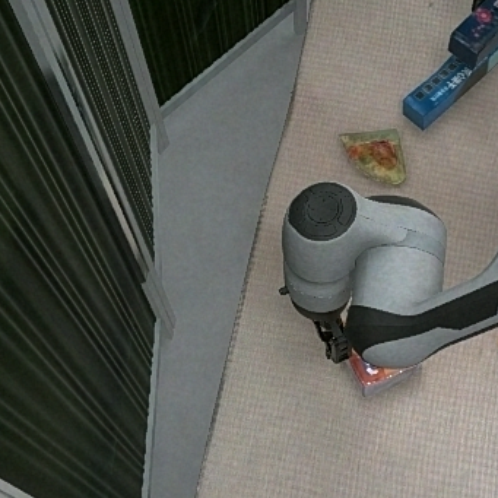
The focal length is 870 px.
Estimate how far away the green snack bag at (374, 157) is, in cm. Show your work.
Physical size ~ 8.1 cm
Edges: (350, 160), (402, 155)
Size in the image = sqrt((402 - 350)**2 + (160 - 155)**2) = 52 px
Depth = focal length * physical size / size in the image = 870 * 8.1 / 52 = 135.5 cm
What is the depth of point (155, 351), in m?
1.882
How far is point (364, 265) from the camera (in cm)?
91.9
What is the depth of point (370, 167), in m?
1.343
